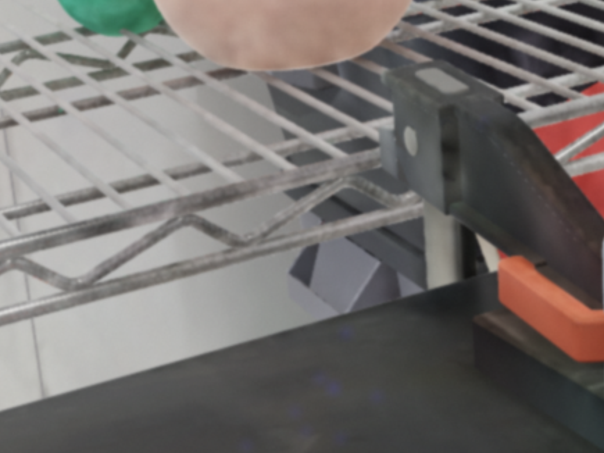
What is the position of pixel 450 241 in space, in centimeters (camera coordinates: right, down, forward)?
(3.5, 0.3, 42.9)

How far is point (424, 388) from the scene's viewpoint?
1.236 feet

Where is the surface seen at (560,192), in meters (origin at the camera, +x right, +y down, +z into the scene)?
(0.053, -0.007, 0.376)

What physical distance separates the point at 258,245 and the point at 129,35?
0.749ft

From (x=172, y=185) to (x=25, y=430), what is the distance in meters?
0.26

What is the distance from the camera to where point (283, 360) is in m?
0.40

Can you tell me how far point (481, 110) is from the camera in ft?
1.32

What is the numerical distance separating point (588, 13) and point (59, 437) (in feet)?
3.87

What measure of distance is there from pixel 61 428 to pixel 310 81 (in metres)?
1.19

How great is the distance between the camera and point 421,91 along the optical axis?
0.42 m

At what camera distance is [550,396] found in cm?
35.9

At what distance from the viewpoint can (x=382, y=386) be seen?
379 millimetres

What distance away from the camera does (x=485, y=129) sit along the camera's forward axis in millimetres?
395

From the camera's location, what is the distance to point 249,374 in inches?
15.35

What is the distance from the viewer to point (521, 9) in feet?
2.69

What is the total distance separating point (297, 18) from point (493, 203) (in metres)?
0.33

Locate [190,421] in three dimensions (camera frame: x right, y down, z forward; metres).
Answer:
(-0.023, 0.040, 0.371)

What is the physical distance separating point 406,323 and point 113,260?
0.688ft
